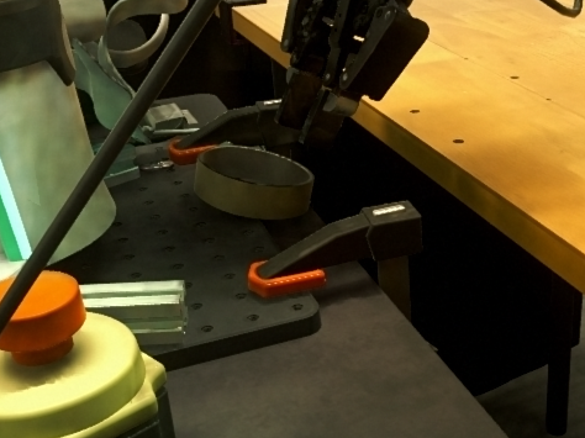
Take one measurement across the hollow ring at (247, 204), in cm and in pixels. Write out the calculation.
Real size ≈ 8.0 cm
Opposite edges: (196, 170), (310, 196)
Size in pixels = √((310 − 196)² + (196 − 170)²) = 117 px
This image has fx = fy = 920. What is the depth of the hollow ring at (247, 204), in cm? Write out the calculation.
Distance = focal length × real size ÷ size in pixels = 920 × 8.0 ÷ 117 = 62.9 cm
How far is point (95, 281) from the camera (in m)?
0.54
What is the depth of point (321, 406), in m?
0.45
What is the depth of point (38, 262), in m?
0.23
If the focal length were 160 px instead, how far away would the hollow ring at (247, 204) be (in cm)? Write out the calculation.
Distance = focal length × real size ÷ size in pixels = 160 × 8.0 ÷ 117 = 10.9 cm
